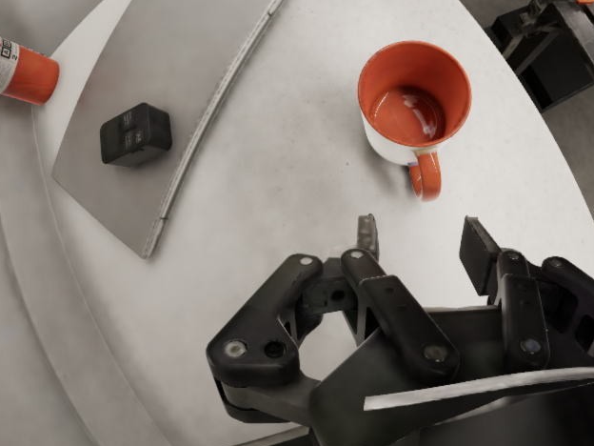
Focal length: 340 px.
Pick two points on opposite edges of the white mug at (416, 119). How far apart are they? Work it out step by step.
True size ≈ 7.2 cm
Edges: (358, 98), (455, 133)
Size in the image = √((455 − 358)² + (133 − 98)²) = 103 px
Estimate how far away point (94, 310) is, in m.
0.368
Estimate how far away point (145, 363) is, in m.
0.358
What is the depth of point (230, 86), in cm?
33.3
